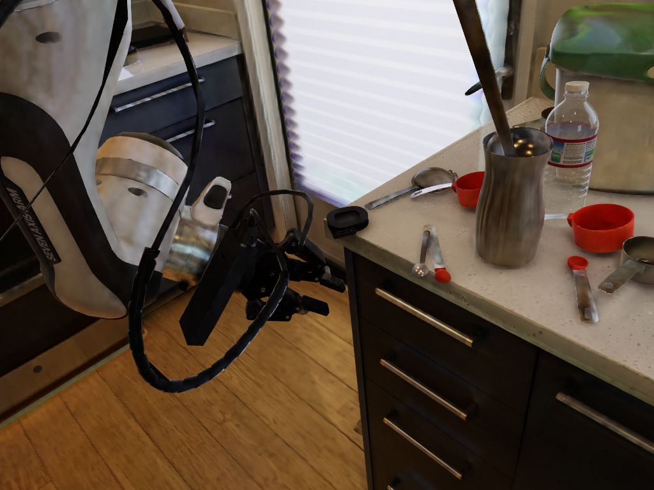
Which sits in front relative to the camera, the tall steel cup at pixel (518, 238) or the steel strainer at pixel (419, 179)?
tall steel cup

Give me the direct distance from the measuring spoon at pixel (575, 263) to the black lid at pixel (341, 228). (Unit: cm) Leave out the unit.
31.8

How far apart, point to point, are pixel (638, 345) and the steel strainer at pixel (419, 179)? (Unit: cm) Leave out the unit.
41.8

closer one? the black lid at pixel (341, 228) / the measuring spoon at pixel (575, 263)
measuring spoon

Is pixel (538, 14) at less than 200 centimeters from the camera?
yes

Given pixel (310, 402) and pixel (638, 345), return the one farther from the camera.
pixel (310, 402)

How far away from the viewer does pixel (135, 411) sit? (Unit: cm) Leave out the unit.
170.5

